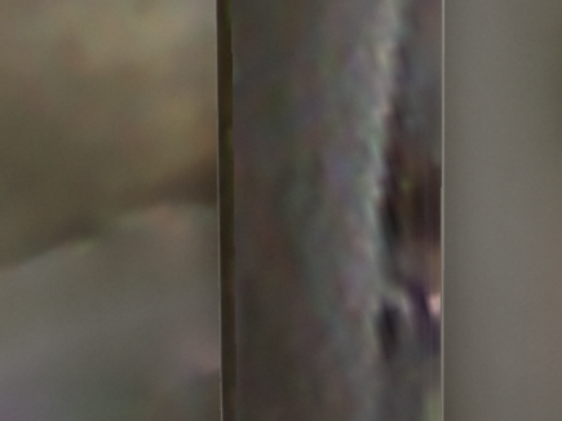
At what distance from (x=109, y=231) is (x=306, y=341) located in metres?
0.049

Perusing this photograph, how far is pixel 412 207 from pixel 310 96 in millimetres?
22

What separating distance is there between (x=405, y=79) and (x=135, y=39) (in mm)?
60

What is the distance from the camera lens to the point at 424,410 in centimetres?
12.1

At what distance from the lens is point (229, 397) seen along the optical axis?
124mm

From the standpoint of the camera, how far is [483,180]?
149 mm

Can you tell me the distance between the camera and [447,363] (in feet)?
0.479

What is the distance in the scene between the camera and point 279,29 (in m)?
0.119

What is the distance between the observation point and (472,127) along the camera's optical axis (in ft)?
0.494

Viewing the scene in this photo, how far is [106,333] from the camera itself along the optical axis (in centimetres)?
15.0

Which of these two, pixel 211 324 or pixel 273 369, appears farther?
pixel 211 324

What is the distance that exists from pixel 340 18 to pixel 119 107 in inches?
2.10

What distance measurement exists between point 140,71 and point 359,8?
0.053 m

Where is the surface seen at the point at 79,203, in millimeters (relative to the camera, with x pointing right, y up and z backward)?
(-37, 1, -153)

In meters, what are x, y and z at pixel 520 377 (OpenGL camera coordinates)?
(0.042, -0.029, -0.145)

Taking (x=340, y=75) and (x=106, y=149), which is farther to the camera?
(x=106, y=149)

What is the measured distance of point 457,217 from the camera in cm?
14.9

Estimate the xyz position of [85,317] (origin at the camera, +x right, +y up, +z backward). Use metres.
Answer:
(-0.035, -0.019, -0.151)

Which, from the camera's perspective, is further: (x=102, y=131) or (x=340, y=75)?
(x=102, y=131)

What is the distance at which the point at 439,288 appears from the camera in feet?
0.401
